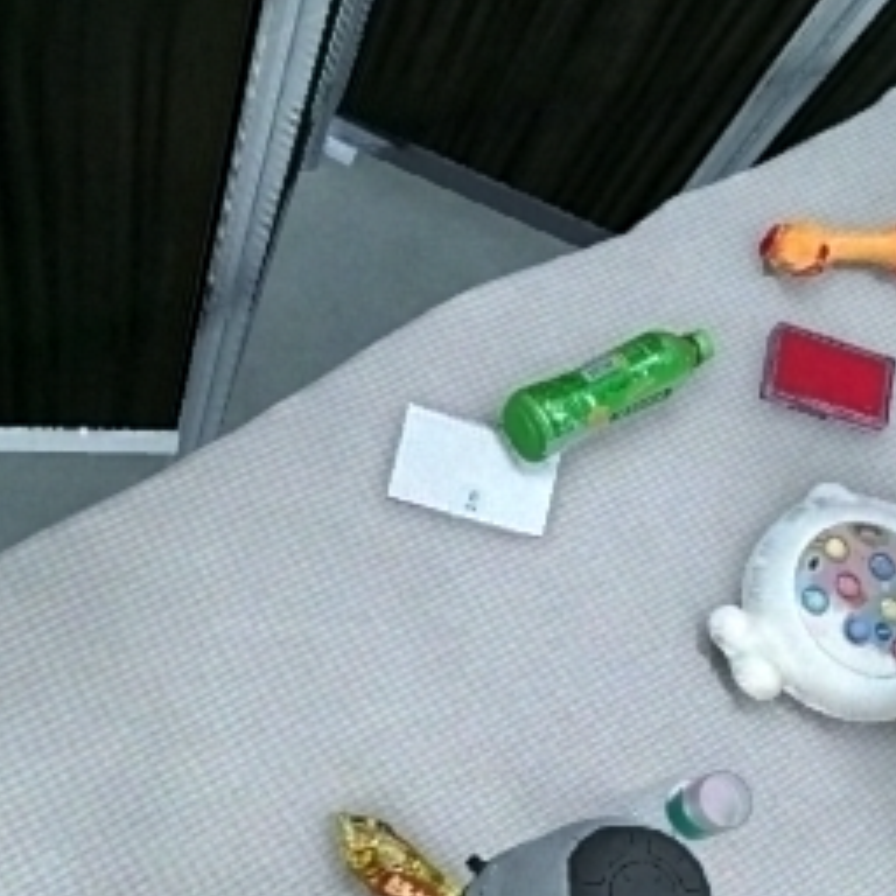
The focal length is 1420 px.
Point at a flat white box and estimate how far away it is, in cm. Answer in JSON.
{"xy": [456, 453], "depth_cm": 126.7}
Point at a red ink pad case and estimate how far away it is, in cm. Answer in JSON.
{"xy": [848, 390], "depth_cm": 135.2}
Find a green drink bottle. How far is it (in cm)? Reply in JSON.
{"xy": [547, 411], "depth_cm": 122.4}
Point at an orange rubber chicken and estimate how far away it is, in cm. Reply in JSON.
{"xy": [803, 246], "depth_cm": 136.9}
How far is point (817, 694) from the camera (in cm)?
122.8
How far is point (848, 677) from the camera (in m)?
1.22
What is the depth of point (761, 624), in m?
1.24
